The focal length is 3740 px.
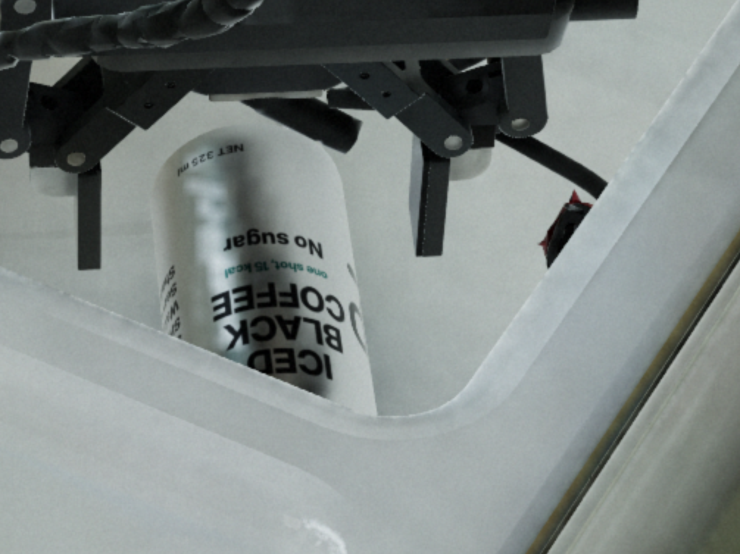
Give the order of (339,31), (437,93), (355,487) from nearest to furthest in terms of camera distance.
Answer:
(355,487), (339,31), (437,93)

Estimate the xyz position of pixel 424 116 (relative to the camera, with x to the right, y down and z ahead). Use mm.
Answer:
(14, -42, 989)

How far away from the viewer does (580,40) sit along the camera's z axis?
3.866ft

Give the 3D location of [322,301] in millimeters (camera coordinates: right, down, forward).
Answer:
(-13, 7, 1039)

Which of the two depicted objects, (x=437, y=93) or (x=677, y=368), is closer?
(x=677, y=368)

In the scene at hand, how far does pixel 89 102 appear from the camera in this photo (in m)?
0.998

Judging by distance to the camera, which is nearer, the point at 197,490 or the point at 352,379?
the point at 197,490

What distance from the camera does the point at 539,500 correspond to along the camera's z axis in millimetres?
800

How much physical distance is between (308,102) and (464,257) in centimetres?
10.9

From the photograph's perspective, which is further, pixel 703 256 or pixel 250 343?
pixel 250 343

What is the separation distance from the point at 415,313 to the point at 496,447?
30.0 centimetres

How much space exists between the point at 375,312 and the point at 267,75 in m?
0.150

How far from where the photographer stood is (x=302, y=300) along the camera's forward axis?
3.395 ft

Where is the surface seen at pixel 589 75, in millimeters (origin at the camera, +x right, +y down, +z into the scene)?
(69, -63, 1176)

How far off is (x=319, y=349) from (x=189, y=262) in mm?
53

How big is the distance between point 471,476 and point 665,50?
1.271ft

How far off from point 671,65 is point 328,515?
1.320ft

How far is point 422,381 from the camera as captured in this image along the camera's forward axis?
42.89 inches

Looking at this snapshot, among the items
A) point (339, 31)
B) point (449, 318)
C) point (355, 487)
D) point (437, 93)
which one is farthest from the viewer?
point (449, 318)

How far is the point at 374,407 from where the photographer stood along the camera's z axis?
103.2 centimetres

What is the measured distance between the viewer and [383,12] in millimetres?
852

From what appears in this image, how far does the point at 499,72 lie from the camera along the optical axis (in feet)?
3.289

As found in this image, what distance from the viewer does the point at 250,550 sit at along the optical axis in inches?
31.76
